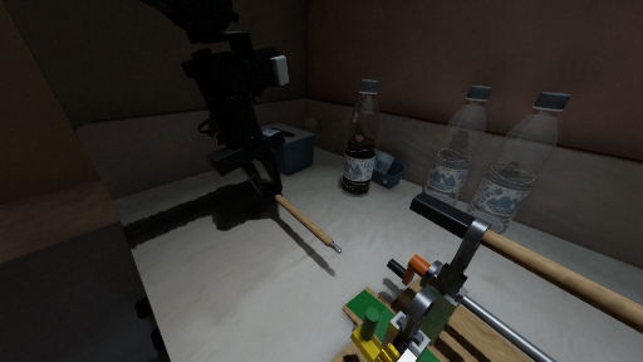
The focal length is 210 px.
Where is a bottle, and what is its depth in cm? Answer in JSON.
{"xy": [364, 135], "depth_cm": 39.1}
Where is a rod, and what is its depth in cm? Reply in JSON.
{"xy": [312, 228], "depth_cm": 29.1}
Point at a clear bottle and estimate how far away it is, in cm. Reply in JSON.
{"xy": [461, 147], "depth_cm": 37.1}
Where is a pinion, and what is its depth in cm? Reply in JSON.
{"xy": [373, 353], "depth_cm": 15.4}
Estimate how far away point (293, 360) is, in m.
0.207
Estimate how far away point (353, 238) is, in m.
0.353
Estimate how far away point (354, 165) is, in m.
0.423
